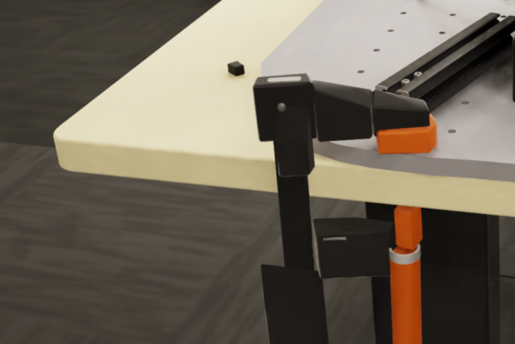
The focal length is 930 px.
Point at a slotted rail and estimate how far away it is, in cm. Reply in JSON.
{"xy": [440, 86], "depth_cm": 61.7}
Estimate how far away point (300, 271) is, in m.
0.595
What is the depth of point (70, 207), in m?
2.084
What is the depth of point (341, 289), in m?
1.738
